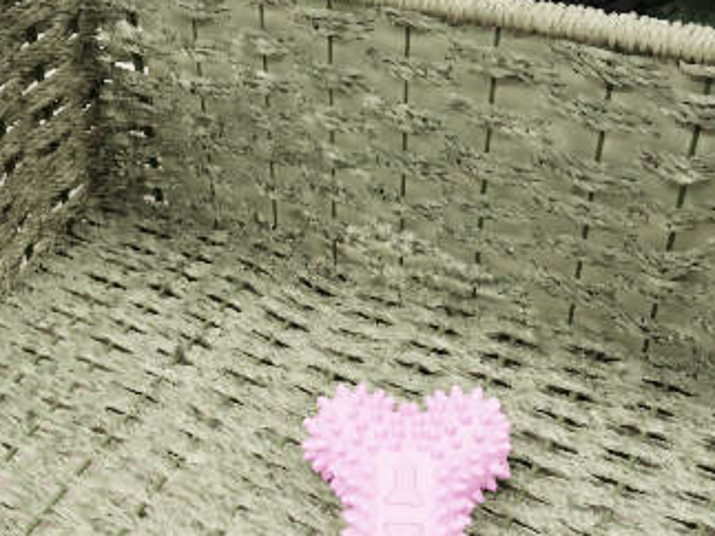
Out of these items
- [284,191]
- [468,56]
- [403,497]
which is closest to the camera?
[403,497]

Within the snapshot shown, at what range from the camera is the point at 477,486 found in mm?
303

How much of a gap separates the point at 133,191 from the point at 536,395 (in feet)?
0.63

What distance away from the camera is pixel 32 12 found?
0.37m

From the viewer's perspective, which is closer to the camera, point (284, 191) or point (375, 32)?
point (375, 32)

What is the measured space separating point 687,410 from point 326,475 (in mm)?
114

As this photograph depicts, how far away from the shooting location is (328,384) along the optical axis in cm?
35.6

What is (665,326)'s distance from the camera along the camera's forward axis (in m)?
0.34

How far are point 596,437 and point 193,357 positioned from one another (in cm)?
13.5

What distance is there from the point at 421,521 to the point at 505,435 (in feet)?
0.13

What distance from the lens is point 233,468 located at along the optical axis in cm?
33.0

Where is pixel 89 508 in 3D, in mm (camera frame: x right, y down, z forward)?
(-84, 75, 323)

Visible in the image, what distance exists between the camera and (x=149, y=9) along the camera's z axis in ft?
1.24

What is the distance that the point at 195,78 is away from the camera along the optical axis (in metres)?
0.38

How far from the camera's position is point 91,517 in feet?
1.05

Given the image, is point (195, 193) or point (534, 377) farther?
point (195, 193)

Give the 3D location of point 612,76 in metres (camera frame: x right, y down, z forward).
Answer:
(0.071, -0.054, 0.307)
